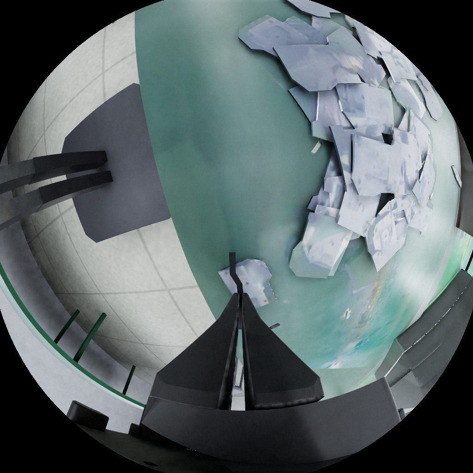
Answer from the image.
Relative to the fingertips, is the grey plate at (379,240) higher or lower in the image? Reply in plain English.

The grey plate at (379,240) is higher in the image.

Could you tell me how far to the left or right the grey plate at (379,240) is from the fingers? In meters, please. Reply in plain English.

Probably 0.108 metres right.

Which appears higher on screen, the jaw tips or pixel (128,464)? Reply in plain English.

In the 2D image, the jaw tips appear higher than pixel (128,464).

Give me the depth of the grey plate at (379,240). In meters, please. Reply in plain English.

Maybe 0.099 metres.

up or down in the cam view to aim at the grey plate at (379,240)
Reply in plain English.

Up, in the image.

